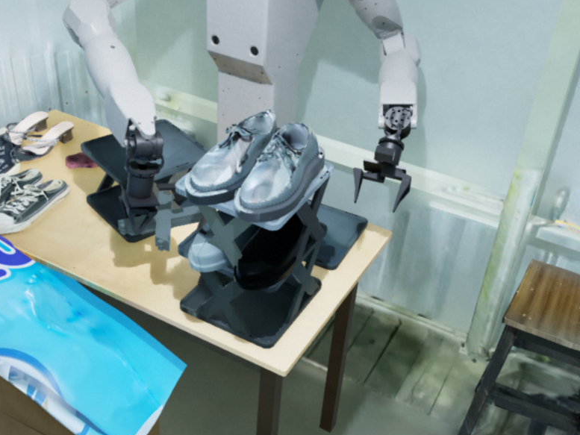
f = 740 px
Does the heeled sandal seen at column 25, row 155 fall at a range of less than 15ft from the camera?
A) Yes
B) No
A
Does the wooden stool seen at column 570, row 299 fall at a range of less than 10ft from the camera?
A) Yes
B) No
A
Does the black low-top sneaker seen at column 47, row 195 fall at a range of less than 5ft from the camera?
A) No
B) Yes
A
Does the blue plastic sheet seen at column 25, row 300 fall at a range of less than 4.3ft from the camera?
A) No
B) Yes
A
